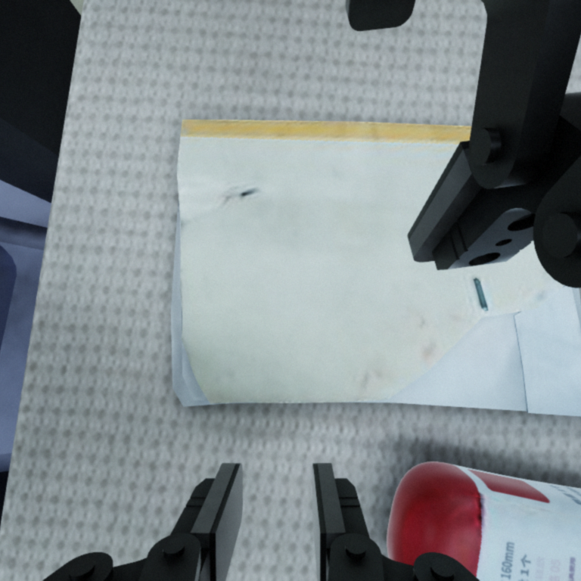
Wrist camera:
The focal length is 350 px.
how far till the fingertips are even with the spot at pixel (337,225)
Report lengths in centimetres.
5.9
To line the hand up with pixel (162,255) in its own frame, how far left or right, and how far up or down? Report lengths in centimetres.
left 6.4, up 8.8
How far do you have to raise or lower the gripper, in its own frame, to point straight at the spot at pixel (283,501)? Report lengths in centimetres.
down 3.5
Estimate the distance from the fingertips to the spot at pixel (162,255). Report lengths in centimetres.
12.8
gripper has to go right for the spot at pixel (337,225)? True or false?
True.
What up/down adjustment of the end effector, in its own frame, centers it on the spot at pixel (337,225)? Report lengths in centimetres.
up 10.3
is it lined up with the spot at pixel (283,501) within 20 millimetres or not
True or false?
False.
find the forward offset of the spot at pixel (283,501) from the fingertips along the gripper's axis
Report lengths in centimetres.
5.2
